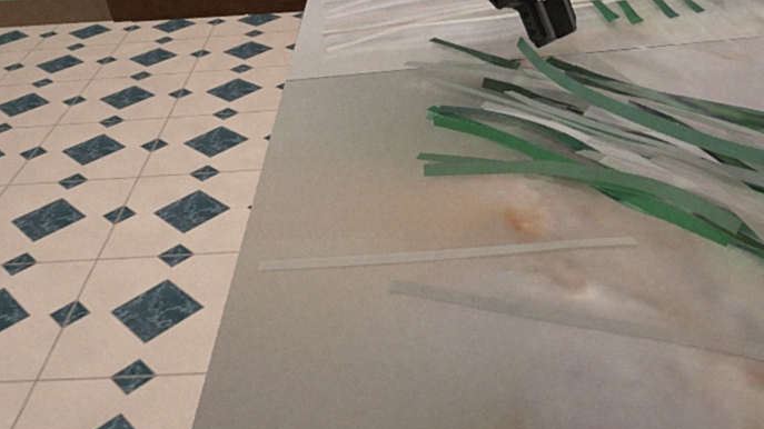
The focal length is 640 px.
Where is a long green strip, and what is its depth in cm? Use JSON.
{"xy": [717, 111], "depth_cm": 46.8}
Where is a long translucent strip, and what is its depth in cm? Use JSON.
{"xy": [617, 327], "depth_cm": 35.0}
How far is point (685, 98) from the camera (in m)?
0.485
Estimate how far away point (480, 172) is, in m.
0.477
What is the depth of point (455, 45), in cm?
65.7
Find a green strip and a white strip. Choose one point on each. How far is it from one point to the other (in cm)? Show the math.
Green strip: pixel (730, 151), depth ≈ 42.5 cm
White strip: pixel (428, 255), depth ≈ 41.6 cm
Difference in the image plane ≈ 21.2 cm
Depth difference = 42.5 − 41.6 = 0.9 cm
Straight-line distance = √(difference in the image plane² + depth difference²) = √(21.2² + 0.9²) = 21.2 cm
